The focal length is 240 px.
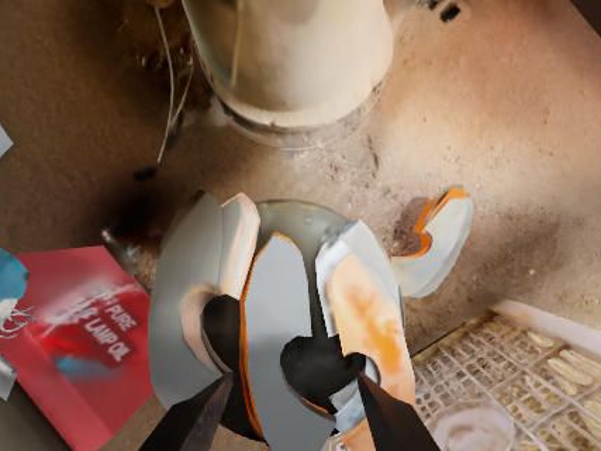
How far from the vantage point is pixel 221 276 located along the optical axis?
0.589 feet

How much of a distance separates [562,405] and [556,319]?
0.119 metres

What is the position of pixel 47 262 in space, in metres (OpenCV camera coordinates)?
(-0.339, 0.049, 0.328)

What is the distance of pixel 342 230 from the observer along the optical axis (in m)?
0.186

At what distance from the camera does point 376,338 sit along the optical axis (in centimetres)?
17.9

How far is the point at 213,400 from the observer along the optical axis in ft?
0.311

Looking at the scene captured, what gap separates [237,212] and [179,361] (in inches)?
4.59

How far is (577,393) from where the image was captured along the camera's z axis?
23.0cm

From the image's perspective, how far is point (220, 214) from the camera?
176mm

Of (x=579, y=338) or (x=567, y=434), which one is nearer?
(x=579, y=338)

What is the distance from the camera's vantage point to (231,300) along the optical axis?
0.192 metres

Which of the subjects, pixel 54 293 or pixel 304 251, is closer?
pixel 304 251

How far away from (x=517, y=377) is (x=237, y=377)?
0.319 meters

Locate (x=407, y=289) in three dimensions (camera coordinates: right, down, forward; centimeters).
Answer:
(14.9, 8.9, 33.7)

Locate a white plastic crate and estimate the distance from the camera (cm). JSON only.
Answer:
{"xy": [493, 420], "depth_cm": 25.4}

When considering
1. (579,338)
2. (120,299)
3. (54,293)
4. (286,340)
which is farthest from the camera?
(120,299)

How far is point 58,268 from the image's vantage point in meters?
0.336

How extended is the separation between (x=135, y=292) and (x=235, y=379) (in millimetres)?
323
